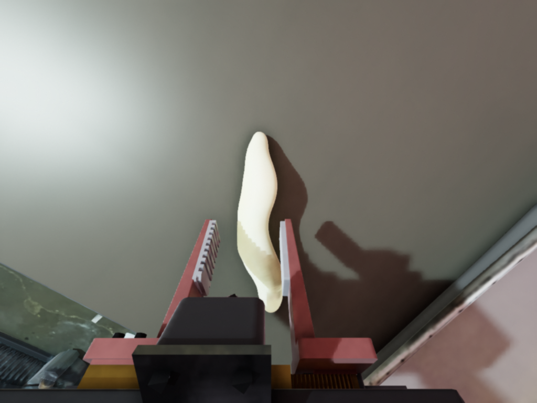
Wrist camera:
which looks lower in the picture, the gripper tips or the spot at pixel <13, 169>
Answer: The gripper tips are lower in the picture.
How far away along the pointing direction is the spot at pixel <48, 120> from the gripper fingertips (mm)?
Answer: 59 mm from the fingertips.
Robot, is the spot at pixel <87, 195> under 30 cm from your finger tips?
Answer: Yes
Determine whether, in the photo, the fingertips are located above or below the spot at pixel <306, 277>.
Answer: In the photo, the fingertips are above the spot at pixel <306, 277>.
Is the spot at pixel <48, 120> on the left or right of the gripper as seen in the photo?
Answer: Confirmed: left.
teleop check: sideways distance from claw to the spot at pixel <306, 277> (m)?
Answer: That's 0.048 m to the right.
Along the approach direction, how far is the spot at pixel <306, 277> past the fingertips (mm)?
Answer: I'd say 8 mm.
